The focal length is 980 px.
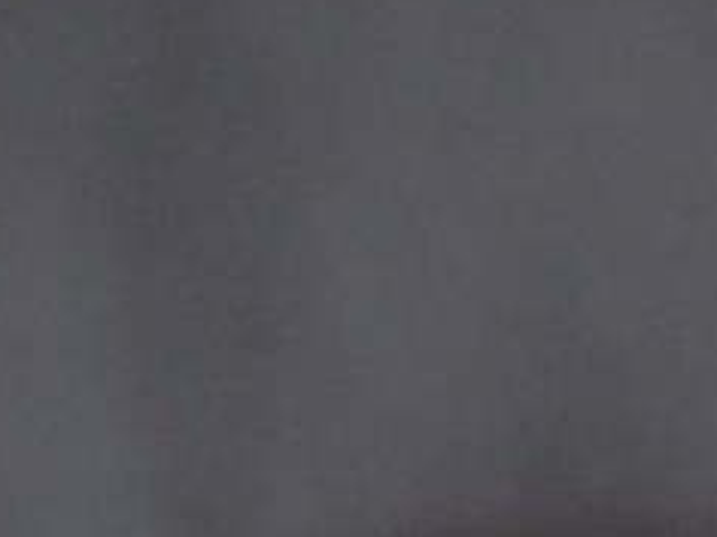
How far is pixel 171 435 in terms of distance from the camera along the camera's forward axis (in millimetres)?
82

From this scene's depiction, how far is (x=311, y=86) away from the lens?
78 mm

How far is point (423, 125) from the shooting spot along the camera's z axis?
0.076m

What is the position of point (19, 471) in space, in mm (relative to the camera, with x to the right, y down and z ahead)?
(-25, 16, 84)

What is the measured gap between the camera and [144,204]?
0.267 ft

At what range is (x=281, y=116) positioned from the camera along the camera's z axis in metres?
0.079

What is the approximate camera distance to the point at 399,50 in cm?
7.7

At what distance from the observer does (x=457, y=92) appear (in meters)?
0.076

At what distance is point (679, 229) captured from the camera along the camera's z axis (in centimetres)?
7.3

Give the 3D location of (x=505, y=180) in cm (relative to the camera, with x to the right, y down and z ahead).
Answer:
(1.2, -0.7, 7.5)

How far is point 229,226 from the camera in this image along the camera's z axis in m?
0.080
